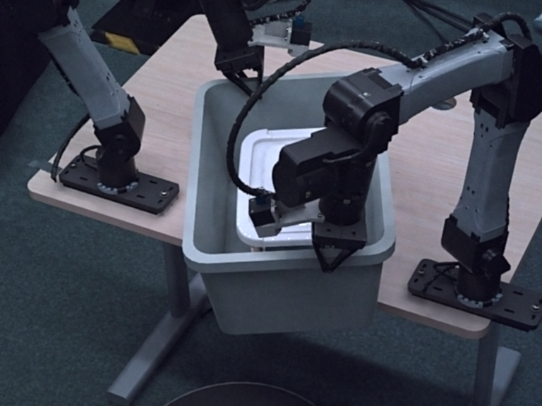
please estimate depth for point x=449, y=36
3.49 m.
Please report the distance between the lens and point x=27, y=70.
3.31 m.
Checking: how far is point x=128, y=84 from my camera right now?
2.31 m.
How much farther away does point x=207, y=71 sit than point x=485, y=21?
0.77 m.
